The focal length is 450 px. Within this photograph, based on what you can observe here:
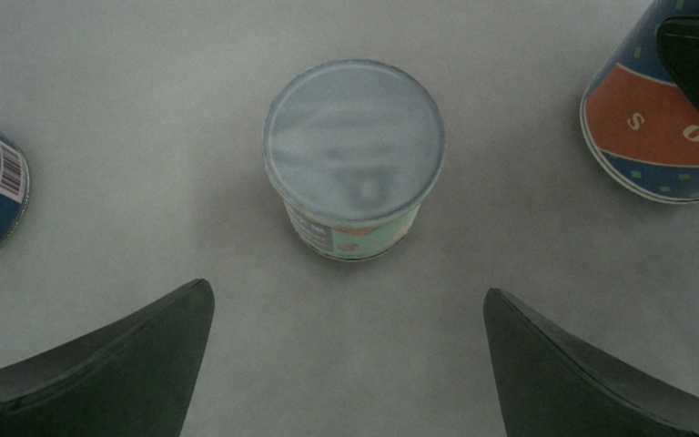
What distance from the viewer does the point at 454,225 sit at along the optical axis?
0.225m

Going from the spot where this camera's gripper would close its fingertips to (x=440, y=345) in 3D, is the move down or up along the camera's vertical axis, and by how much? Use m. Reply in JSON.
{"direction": "down", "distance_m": 0.039}

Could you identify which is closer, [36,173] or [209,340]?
[209,340]

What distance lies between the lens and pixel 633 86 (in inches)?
7.24

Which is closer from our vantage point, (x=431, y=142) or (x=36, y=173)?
(x=431, y=142)

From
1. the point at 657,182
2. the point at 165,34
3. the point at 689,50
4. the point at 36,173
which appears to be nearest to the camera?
the point at 689,50

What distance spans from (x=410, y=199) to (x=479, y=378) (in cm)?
9.6

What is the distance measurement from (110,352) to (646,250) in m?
0.233

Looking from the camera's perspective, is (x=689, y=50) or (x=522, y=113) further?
(x=522, y=113)

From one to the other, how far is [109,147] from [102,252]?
0.187 feet

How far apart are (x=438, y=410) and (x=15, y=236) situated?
0.217m

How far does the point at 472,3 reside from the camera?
10.54 inches

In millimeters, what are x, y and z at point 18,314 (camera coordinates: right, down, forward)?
(-154, 45, 211)

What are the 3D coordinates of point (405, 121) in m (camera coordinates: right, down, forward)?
(0.021, -0.036, 0.168)

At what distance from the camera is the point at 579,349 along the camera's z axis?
9.5 cm

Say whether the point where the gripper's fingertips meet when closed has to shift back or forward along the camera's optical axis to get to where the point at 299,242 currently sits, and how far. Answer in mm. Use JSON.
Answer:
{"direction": "forward", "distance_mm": 84}

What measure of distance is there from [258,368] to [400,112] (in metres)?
0.127

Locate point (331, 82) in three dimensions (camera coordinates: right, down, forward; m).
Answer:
(-0.007, -0.052, 0.174)

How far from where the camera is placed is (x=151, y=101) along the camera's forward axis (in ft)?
0.808

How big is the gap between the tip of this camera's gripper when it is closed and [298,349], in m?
0.082

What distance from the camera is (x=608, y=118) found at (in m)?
0.203

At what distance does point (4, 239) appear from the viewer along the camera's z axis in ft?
0.718

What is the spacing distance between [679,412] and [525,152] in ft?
0.610

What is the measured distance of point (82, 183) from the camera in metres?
0.231

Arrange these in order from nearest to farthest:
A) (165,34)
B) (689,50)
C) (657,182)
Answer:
(689,50), (657,182), (165,34)

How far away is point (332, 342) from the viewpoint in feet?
0.680

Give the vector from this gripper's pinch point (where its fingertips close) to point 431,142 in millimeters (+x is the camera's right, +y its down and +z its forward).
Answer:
(31, -47, 27)
